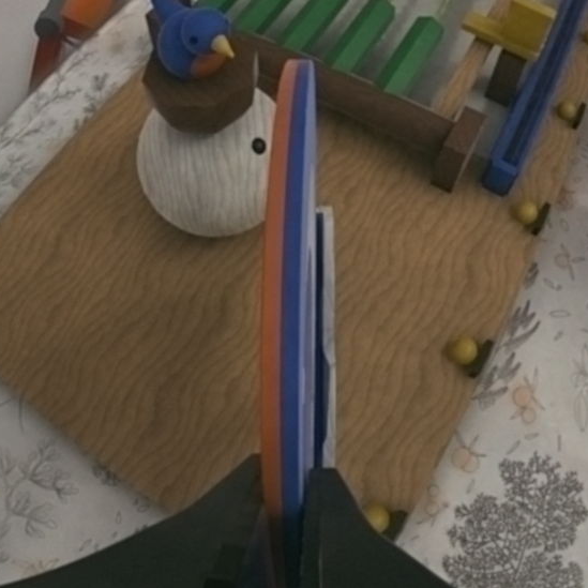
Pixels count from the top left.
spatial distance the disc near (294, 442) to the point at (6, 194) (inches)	13.3
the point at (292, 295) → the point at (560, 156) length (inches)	12.6
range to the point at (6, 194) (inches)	13.3
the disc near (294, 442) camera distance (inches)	2.8
